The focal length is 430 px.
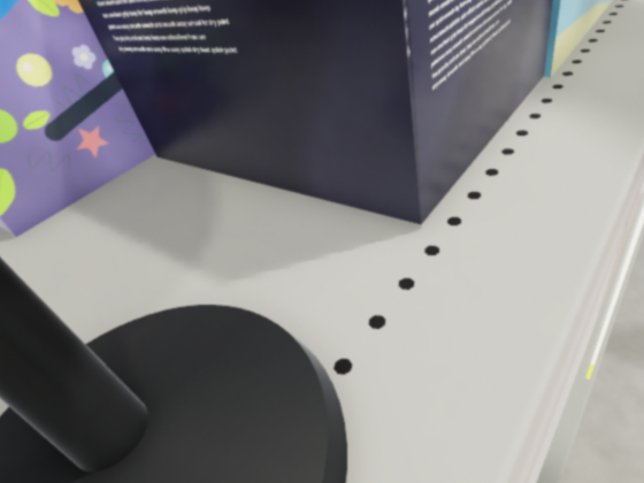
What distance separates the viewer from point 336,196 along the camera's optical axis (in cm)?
17.1

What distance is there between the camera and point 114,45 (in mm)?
203

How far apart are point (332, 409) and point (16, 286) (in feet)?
0.221

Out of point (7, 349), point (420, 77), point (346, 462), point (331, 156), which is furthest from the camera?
point (331, 156)

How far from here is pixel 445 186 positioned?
0.525ft

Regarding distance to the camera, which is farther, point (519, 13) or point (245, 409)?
point (519, 13)

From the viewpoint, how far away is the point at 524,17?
0.180 m

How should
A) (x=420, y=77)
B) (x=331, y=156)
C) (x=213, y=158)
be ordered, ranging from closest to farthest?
(x=420, y=77) < (x=331, y=156) < (x=213, y=158)

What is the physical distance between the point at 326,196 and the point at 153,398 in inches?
4.00

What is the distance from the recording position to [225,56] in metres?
0.161

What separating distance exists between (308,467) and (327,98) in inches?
4.27

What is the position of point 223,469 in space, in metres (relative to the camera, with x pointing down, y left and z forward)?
(0.046, 0.020, 0.086)

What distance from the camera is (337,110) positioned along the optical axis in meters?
0.144

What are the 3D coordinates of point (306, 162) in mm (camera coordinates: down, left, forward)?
(-31, 6, 170)

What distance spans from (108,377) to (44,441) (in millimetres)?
31

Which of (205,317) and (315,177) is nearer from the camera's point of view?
(205,317)

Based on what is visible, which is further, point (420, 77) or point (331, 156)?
point (331, 156)

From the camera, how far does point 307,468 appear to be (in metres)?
0.087

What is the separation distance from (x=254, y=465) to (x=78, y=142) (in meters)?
0.194

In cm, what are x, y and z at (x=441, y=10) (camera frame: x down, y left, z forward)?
(-6.6, -3.4, 12.5)

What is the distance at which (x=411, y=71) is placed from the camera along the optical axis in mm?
120

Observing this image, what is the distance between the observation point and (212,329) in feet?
0.393
